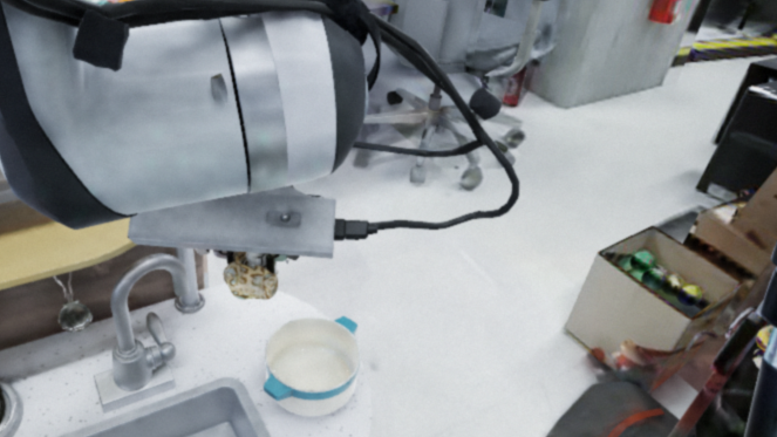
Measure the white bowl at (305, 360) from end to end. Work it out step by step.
Real size ≈ 13.2 cm
Endpoints: (312, 317), (312, 415)
Apparent size = 415 − 317 = 98 px
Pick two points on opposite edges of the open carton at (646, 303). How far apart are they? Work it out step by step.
Real size ≈ 38.4 cm
Endpoints: (605, 366), (685, 244)
Apparent size = √((685 − 605)² + (366 − 244)²) = 146 px
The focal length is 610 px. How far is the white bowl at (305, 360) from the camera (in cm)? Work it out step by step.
Distance = focal length × real size / apparent size = 610 × 13.2 / 98 = 82.2 cm
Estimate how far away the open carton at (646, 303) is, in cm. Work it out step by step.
Distance = focal length × real size / apparent size = 610 × 38.4 / 146 = 160.4 cm
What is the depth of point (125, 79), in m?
0.264
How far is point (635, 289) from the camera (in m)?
1.485
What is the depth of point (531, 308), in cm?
178.7
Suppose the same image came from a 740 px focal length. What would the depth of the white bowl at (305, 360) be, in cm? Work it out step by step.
Distance = focal length × real size / apparent size = 740 × 13.2 / 98 = 99.7 cm
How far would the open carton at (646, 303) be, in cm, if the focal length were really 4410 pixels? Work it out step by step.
Distance = focal length × real size / apparent size = 4410 × 38.4 / 146 = 1159.9 cm
